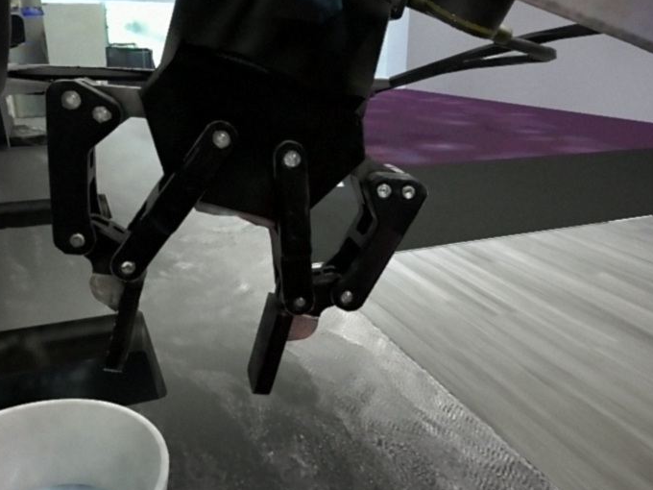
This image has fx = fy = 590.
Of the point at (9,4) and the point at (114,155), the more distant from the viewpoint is the point at (114,155).
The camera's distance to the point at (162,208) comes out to 20.2 cm.
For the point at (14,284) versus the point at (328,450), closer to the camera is the point at (328,450).
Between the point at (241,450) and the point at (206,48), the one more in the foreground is the point at (206,48).
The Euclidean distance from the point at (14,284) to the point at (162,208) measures 44.1 cm.
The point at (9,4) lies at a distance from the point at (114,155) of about 118.4 cm.
